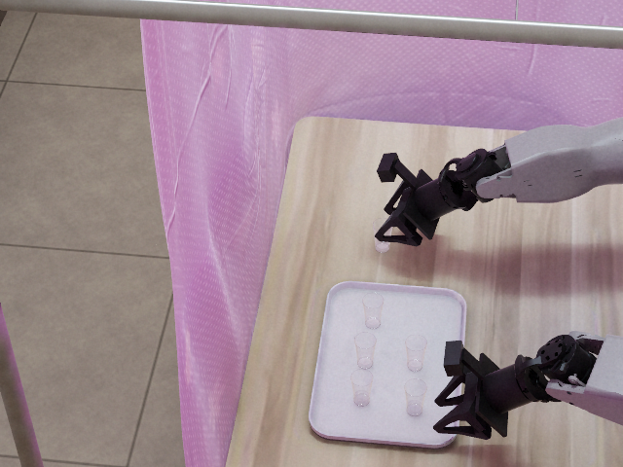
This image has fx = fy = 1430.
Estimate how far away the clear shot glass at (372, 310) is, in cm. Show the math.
Actual size ≈ 5.7 cm
Edge pixels: (372, 293), (372, 328)
Size in pixels = 328 - 293 = 35 px
Distance = focal length * actual size / size in pixels = 1430 * 5.7 / 35 = 232.9 cm
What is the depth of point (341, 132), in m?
2.563
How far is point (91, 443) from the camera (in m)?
3.004
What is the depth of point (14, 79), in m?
3.858
